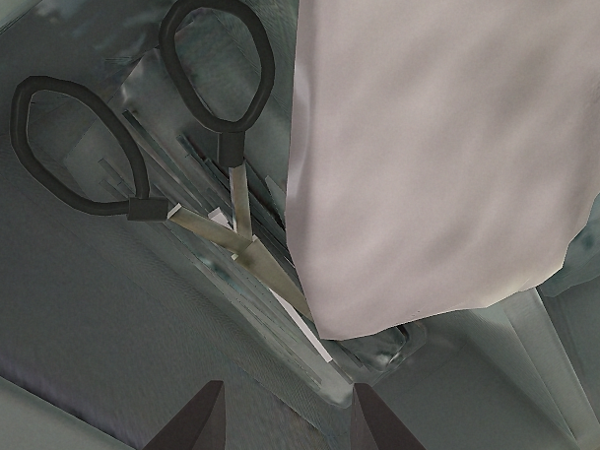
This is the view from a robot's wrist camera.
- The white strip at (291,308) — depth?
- About 23.3 centimeters
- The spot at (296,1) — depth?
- About 11.9 centimeters
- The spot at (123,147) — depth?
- About 16.9 centimeters
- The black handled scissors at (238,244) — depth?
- About 20.0 centimeters
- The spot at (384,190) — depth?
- About 12.1 centimeters
